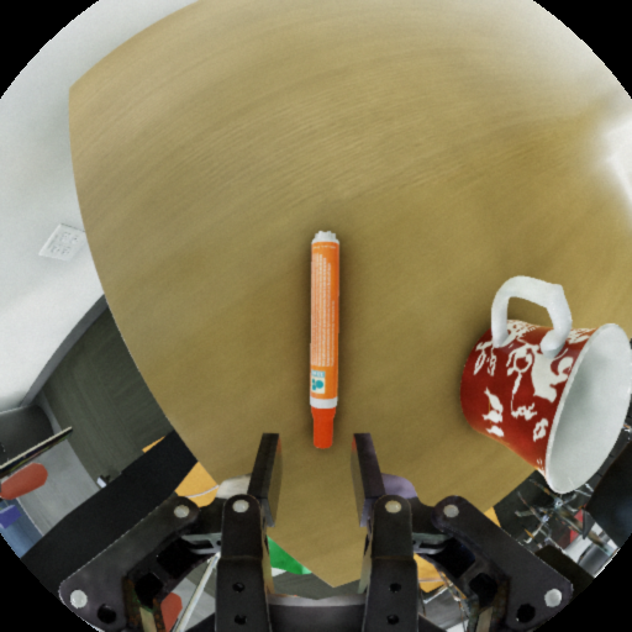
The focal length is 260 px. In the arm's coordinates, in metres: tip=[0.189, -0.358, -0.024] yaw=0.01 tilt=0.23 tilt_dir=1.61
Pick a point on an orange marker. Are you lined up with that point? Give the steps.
Orange marker: pixel (320, 372)
Going straight down, the gripper lands at: (316, 417)
Gap right in the image ≈ 0.002 m
Gap up in the image ≈ 0.029 m
Image right, in the arm's axes = (cos(yaw), sin(yaw)) = (cos(0.01), sin(0.01)) = (1.000, 0.010)
Image up, in the arm's axes = (-sin(yaw), cos(yaw)) = (-0.010, 1.000)
Move = gap right * image right + gap up * image up = 0.002 * (1.000, 0.010) + 0.029 * (-0.010, 1.000) = (0.002, 0.029) m
Target = tip + move = (0.189, -0.358) + (0.002, 0.029) = (0.191, -0.329) m
Length of the move = sqrt(0.002^2 + 0.029^2) = 0.029 m
Lined up (within 0.02 m)? 0.029 >= 0.02, so no
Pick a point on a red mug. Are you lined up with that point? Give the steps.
Red mug: pixel (573, 395)
Going straight down, the gripper lands at: (316, 417)
Gap right in the image ≈ 0.185 m
Gap up in the image ≈ 0.004 m
Image right, in the arm's axes = (cos(yaw), sin(yaw)) = (cos(0.01), sin(0.01)) = (1.000, 0.010)
Image up, in the arm's axes = (-sin(yaw), cos(yaw)) = (-0.010, 1.000)
Move = gap right * image right + gap up * image up = 0.185 * (1.000, 0.010) + 0.004 * (-0.010, 1.000) = (0.185, 0.006) m
Target = tip + move = (0.189, -0.358) + (0.185, 0.006) = (0.374, -0.352) m
Length of the move = sqrt(0.185^2 + 0.006^2) = 0.185 m
Lined up (within 0.02 m)? 0.185 >= 0.02, so no
